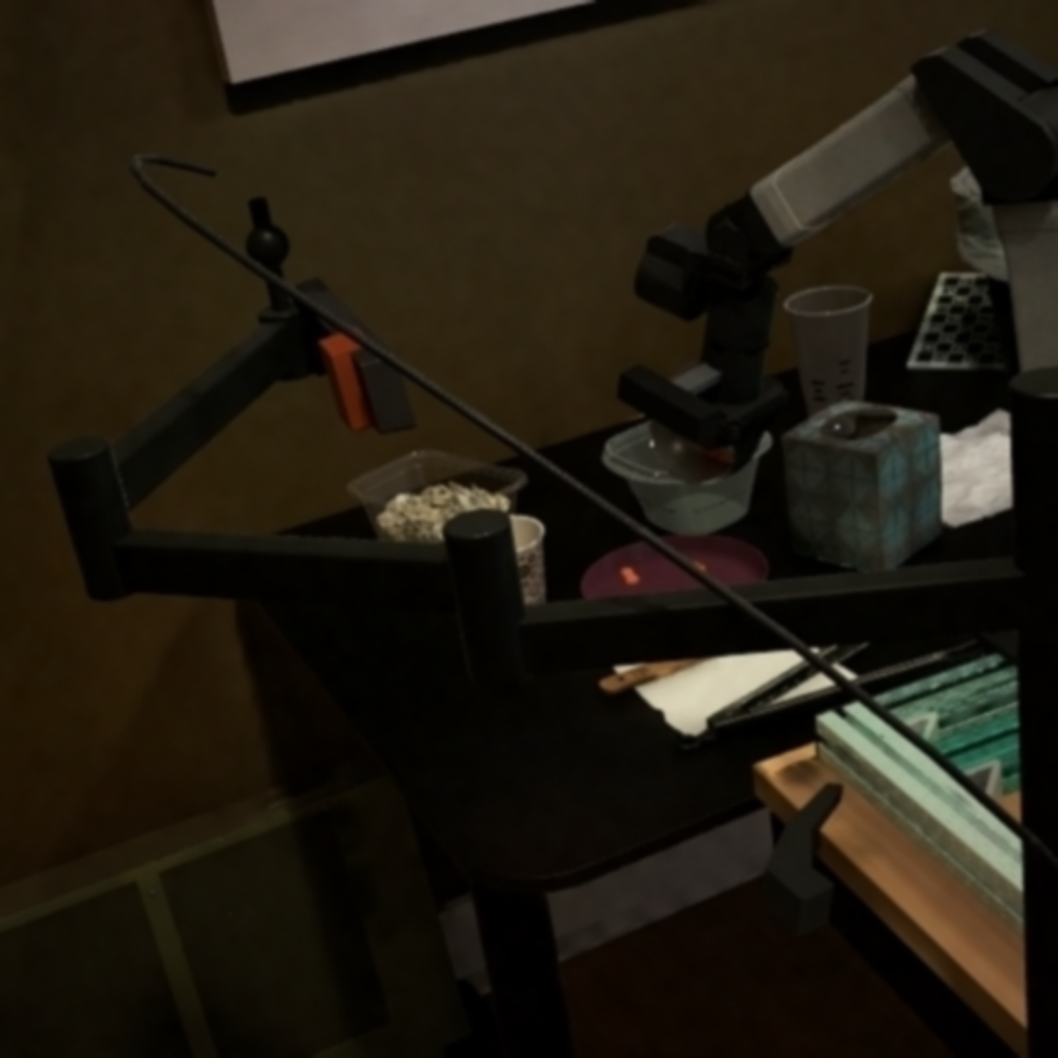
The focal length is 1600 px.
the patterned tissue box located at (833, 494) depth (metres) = 1.57
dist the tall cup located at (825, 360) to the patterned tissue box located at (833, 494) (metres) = 0.29
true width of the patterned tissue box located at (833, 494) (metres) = 0.16
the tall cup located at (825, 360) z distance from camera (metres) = 1.82
